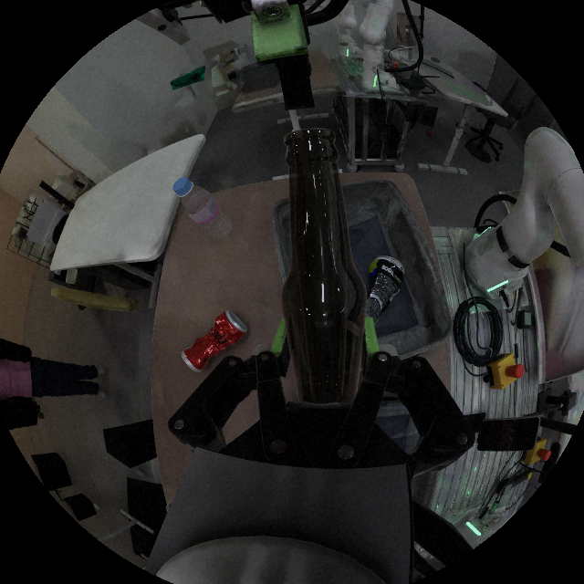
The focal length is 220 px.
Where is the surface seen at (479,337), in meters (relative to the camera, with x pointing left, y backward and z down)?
(-0.484, -0.404, 0.116)

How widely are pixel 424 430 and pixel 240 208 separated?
499 millimetres

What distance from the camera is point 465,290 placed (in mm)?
430

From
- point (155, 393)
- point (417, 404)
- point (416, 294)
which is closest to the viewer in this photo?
point (417, 404)

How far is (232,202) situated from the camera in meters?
0.474

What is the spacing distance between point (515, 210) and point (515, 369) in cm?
34.4

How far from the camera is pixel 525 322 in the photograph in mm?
338

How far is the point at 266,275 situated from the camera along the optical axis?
0.402m

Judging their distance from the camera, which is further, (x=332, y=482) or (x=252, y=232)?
(x=252, y=232)

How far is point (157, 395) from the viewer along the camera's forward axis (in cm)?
38.1

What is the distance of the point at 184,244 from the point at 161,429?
17.35 inches

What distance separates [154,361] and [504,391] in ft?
2.936

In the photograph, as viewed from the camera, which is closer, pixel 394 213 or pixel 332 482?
pixel 332 482

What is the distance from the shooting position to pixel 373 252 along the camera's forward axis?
370 mm

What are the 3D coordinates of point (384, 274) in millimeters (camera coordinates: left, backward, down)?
(-135, -297, -26)

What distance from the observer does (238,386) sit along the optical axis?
0.389 ft

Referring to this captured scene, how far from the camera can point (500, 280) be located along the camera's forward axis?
33.2 centimetres
